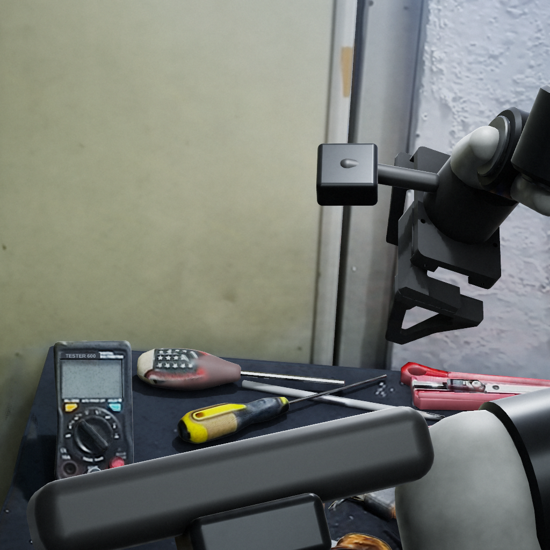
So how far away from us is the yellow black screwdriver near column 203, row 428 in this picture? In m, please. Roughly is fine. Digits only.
1.6
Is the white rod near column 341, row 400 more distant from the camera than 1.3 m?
yep
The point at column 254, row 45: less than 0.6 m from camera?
nope
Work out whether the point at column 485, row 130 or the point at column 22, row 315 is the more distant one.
point at column 22, row 315
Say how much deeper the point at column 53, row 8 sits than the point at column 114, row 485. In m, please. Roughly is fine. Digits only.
0.7
